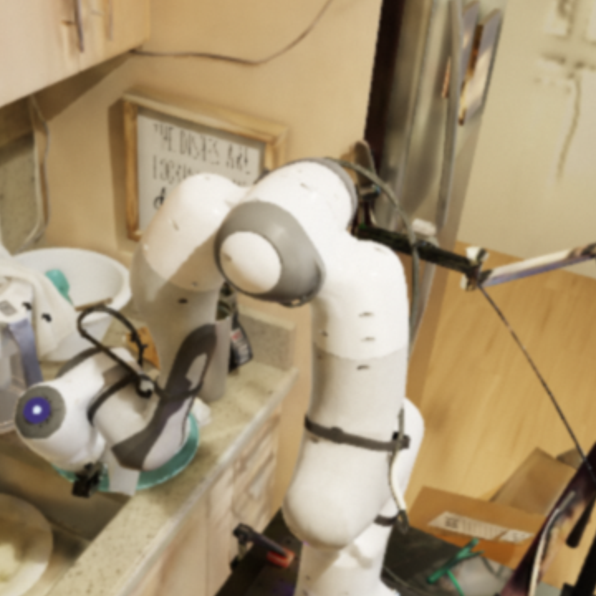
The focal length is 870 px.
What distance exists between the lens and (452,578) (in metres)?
1.406

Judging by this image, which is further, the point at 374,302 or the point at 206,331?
the point at 206,331

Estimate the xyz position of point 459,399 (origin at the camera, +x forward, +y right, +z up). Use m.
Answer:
(3.183, 0.594, -0.375)

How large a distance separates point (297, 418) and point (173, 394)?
784 millimetres

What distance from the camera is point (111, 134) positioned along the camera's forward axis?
167.1 cm

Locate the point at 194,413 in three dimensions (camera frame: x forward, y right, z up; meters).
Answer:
(1.569, -0.188, -0.209)

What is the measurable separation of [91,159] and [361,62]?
61.0 cm

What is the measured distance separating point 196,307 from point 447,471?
6.629 ft

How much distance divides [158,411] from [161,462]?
99mm

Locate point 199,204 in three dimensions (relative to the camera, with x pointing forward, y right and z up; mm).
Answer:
(942, -107, 101)

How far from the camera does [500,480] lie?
2.837 metres

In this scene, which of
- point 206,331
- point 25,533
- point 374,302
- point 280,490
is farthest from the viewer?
point 280,490

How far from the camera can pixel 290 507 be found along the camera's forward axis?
3.242 feet

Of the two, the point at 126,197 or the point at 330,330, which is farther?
the point at 126,197

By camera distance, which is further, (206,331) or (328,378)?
(206,331)

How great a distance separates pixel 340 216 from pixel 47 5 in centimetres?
61.4

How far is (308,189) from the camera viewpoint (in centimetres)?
91.7

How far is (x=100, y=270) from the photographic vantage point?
71.02 inches

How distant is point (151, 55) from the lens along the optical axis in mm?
1545

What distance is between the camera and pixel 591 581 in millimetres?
1341

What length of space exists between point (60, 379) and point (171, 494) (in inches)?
15.32

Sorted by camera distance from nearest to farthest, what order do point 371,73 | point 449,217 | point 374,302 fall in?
1. point 374,302
2. point 371,73
3. point 449,217

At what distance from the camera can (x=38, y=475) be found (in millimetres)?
1515
